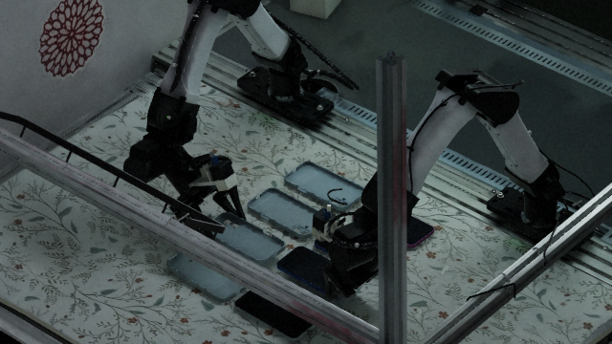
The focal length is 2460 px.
<question>Tell me how far into the scene the surface at 299,323 sits, measured from the camera.</question>
<answer>The surface at 299,323 appears at a camera distance of 4.27 m.</answer>
<question>Using depth, how far is the surface at 456,99 from the black phone at 305,267?</question>
<answer>The black phone at 305,267 lies at a distance from the surface at 456,99 of about 0.46 m.</answer>
<question>So how far away from us is the black phone at 305,267 in this picture?</question>
<answer>Looking through the camera, the black phone at 305,267 is about 4.35 m away.</answer>
<question>Quick one: depth of the surface at 349,180?</question>
<answer>Judging by eye, the surface at 349,180 is 4.58 m from the camera.</answer>
<question>For the surface at 10,140 and the surface at 184,146, which is farther from the camera?</question>
<answer>Of the surface at 10,140 and the surface at 184,146, the one sitting further away is the surface at 184,146.</answer>
